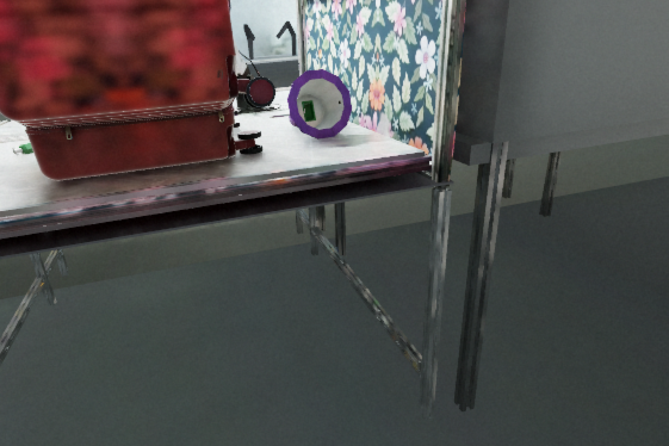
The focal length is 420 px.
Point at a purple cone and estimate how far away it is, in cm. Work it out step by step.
Location: (316, 92)
Edge pixels: (314, 70), (324, 138)
Size in pixels = sqrt((324 - 314)**2 + (138 - 70)**2) = 69 px
Actual size ~ 16.8 cm
Depth = focal length * actual size / size in pixels = 420 * 16.8 / 69 = 102.3 cm
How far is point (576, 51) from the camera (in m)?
0.855
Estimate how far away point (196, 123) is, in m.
0.860
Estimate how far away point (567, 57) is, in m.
0.855
